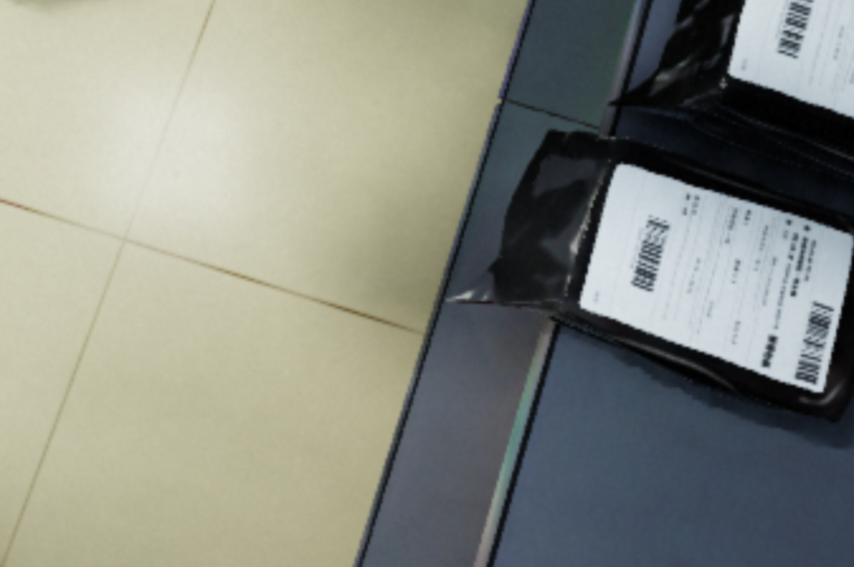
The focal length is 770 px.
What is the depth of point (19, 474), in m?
1.094
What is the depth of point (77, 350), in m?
1.121
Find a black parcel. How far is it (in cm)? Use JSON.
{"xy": [723, 305], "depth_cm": 46.0}
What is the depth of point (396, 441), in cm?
95.1
